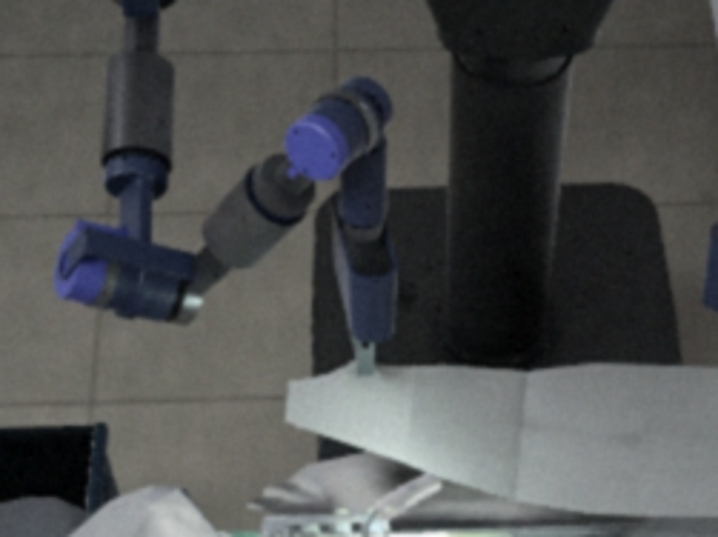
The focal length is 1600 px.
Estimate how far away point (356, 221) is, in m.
1.580
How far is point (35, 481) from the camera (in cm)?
230.7
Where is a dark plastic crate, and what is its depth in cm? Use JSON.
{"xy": [18, 461], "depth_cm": 226.1}
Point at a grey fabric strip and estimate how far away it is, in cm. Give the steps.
Pixel: (687, 467)
Opposite edges: (522, 502), (525, 371)
Size in pixels = √((525 − 522)² + (502 − 371)²) = 131 px
Actual size ≈ 15.4 cm
Depth = focal length × actual size ÷ size in pixels = 1600 × 15.4 ÷ 131 = 188.1 cm
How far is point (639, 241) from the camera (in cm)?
262.2
